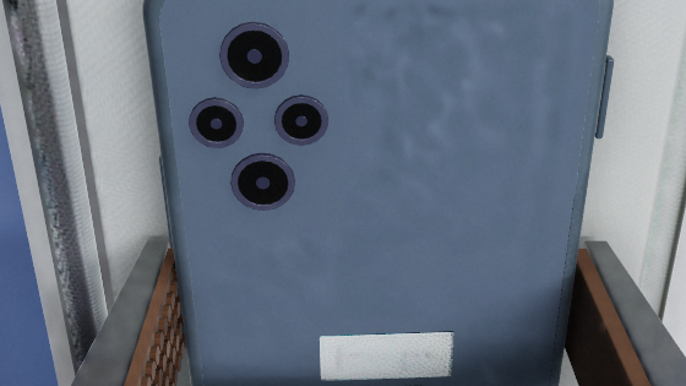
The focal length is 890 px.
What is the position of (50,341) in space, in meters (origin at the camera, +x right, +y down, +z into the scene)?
(-0.075, 0.038, 0.228)

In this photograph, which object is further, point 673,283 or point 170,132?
point 673,283

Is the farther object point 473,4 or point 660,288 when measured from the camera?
point 660,288

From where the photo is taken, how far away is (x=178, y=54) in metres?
0.143

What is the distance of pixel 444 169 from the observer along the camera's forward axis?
15.5 cm

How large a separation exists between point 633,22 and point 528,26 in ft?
0.095

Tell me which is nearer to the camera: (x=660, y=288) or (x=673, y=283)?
(x=660, y=288)

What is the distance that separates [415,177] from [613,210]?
0.048m

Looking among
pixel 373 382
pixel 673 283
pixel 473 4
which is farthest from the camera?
pixel 673 283

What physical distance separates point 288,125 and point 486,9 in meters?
0.037

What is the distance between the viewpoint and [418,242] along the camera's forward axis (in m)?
0.162

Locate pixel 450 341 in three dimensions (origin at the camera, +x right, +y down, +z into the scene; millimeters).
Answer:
(21, 29, 174)

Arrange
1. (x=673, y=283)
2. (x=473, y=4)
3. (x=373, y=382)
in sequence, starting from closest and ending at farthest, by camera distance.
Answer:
(x=473, y=4)
(x=373, y=382)
(x=673, y=283)

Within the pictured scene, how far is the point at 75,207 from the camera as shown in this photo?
17.6 cm

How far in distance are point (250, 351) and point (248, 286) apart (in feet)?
0.051

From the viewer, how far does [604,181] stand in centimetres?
17.6

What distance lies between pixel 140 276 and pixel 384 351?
0.162 ft

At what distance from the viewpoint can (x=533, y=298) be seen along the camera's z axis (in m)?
0.170

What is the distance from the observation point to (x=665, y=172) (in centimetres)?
17.5

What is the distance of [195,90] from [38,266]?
0.299 ft

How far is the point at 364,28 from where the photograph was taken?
5.59 inches

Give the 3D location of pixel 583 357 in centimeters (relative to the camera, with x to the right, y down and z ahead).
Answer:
(4.5, 3.0, 16.5)

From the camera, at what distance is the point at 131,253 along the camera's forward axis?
18.3 centimetres
